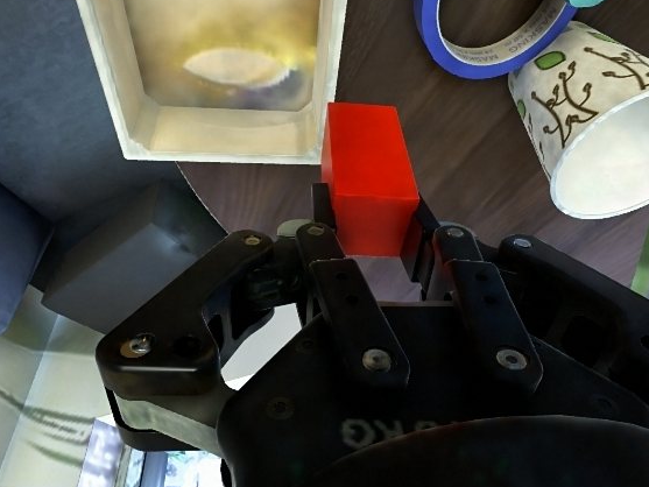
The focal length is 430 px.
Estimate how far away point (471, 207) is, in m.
0.418
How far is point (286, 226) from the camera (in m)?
0.140
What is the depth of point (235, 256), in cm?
11.3
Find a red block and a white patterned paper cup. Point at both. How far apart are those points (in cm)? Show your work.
Red block: pixel (359, 203), depth ≈ 14.3 cm
White patterned paper cup: pixel (623, 150), depth ≈ 28.6 cm
Offset across the image ≈ 19.9 cm
Depth offset = 28.6 - 14.3 = 14.3 cm
Total distance = √(offset across the image² + depth offset²) = √(19.9² + 14.3²) = 24.5 cm
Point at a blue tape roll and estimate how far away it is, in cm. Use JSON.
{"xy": [424, 13], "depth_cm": 25.7}
